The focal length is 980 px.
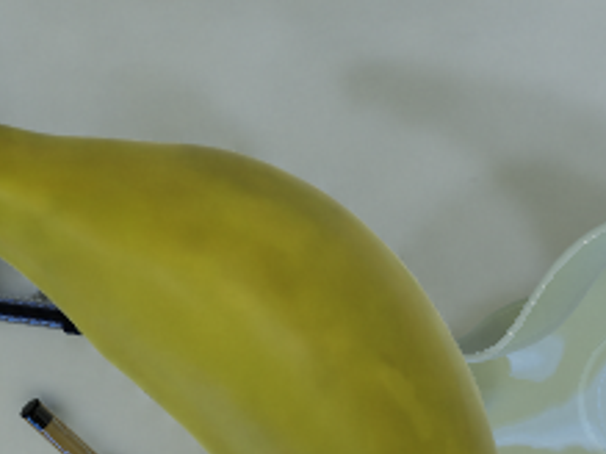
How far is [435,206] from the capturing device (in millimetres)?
260

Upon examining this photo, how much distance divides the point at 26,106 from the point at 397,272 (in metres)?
0.171

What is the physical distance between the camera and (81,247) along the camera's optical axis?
11.7cm

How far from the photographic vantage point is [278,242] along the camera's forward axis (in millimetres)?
116

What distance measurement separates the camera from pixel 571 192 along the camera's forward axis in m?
0.247

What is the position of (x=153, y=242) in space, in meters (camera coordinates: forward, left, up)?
(0.115, 0.017, -0.002)

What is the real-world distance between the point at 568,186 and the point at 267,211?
0.147 metres

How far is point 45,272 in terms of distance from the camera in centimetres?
12.2

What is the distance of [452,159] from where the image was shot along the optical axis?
249 millimetres

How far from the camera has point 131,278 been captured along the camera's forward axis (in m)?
0.115

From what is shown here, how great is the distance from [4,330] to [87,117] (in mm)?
97

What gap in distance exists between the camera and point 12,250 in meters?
0.123

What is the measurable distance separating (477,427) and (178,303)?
0.045 meters

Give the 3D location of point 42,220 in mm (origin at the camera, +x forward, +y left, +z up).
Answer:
(119, 30, 1)
